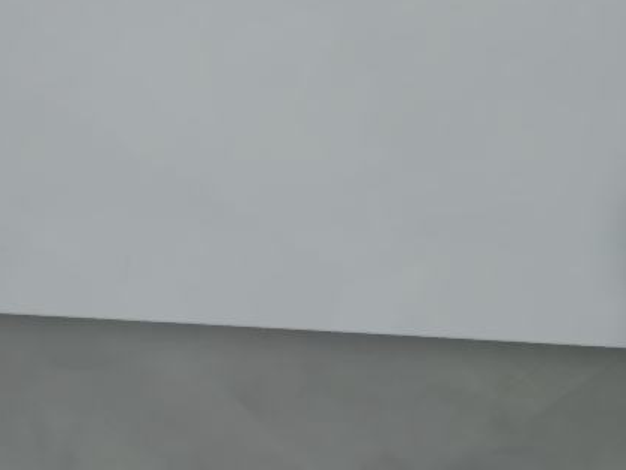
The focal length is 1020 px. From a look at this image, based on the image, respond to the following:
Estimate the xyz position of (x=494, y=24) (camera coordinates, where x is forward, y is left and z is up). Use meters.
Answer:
(0.241, -0.043, 0.050)

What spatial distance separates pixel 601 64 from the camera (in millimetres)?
243

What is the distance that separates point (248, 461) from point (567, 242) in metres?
0.129

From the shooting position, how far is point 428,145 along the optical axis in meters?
0.259

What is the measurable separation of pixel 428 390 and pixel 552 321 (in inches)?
1.88

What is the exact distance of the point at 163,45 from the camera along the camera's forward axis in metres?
0.253

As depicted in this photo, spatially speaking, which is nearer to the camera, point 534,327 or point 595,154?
point 595,154

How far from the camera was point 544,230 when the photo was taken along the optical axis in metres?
0.268

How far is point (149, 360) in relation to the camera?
1.031 feet

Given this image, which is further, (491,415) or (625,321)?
(491,415)

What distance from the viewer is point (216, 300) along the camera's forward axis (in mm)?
291

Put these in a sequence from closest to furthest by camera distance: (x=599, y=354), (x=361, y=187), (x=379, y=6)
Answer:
(x=379, y=6), (x=361, y=187), (x=599, y=354)

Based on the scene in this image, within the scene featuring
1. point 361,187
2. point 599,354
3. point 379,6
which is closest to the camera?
point 379,6

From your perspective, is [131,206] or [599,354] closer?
[131,206]

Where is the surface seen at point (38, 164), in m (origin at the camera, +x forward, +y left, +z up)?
(0.274, 0.073, 0.019)

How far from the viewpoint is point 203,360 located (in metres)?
0.312

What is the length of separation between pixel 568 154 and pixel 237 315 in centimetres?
10.3

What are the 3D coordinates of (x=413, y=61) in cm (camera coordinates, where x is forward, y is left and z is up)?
(24.8, -2.5, 4.2)

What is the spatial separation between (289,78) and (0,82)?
7.4 cm

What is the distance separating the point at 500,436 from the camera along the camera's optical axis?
1.044ft

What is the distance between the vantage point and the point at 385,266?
27.9 cm

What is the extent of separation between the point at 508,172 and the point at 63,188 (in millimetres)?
118

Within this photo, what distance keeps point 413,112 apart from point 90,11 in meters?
0.083
